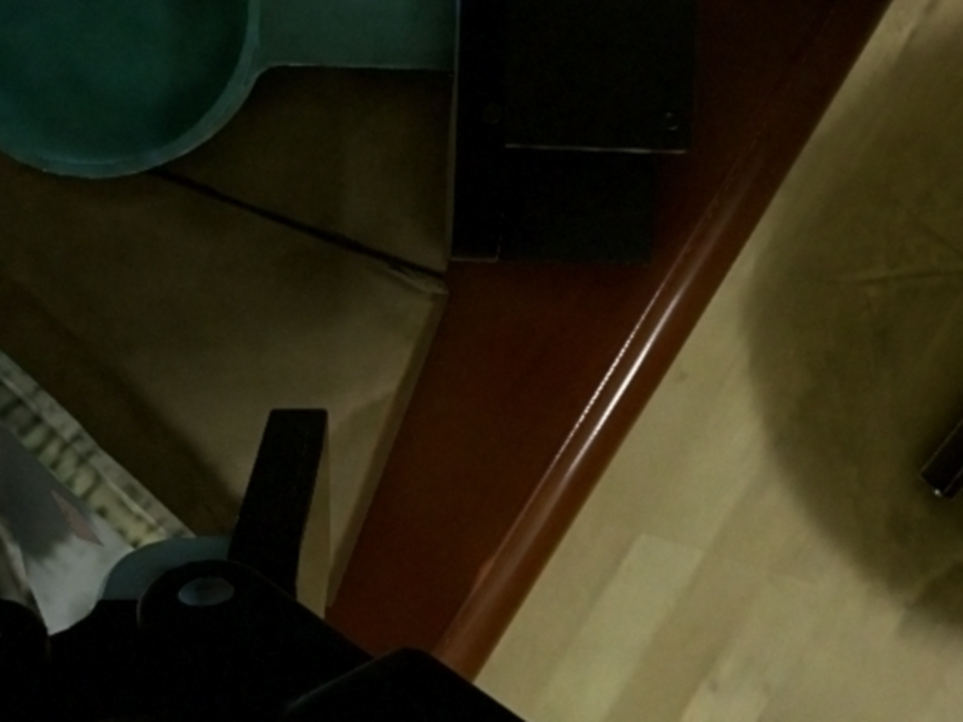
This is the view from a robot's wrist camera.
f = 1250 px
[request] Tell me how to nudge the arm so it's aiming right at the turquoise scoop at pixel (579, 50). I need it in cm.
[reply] Left 0.0 cm / up 3.9 cm
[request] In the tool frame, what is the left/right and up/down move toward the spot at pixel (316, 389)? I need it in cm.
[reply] Left 5.6 cm / down 4.3 cm
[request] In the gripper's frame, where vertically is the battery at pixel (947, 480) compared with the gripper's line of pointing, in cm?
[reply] Down 12.8 cm
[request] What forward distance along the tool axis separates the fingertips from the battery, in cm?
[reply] 21.6 cm
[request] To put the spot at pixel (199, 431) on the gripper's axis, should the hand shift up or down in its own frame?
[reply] Down
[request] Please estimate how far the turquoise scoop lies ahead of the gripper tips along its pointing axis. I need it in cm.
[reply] 8.4 cm
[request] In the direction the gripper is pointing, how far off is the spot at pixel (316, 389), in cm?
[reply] 11.3 cm
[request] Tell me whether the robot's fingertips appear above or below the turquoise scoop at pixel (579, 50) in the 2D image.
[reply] Below
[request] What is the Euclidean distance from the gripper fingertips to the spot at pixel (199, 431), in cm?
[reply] 15.1 cm
